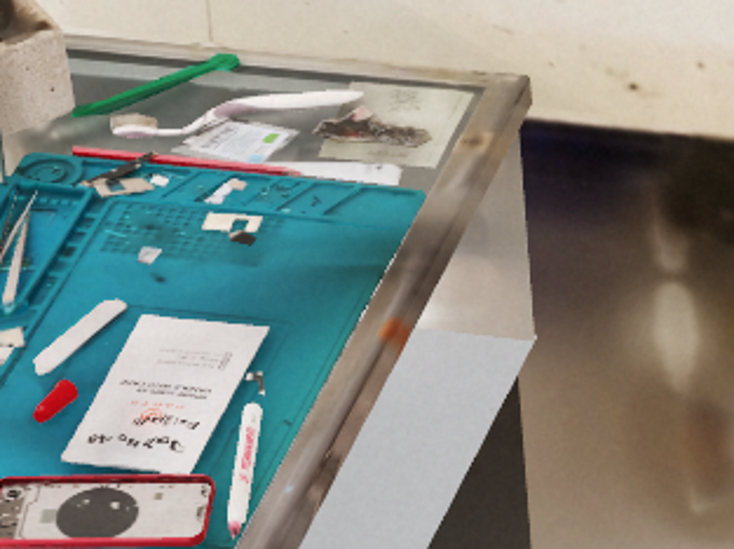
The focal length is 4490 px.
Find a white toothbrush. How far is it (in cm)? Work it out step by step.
Location: (306, 102)
Edges: (112, 130), (362, 95)
Size in the image = sqrt((362 - 112)^2 + (130 - 95)^2) = 252 px
Physical size: about 18.7 cm
Distance = focal length * physical size / size in the image = 4490 * 18.7 / 252 = 333.2 cm
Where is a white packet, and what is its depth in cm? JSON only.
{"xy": [191, 381], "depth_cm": 304.0}
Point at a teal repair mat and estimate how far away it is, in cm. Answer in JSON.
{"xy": [301, 296], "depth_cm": 312.9}
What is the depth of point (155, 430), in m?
2.994
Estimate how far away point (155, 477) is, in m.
2.949
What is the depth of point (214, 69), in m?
3.374
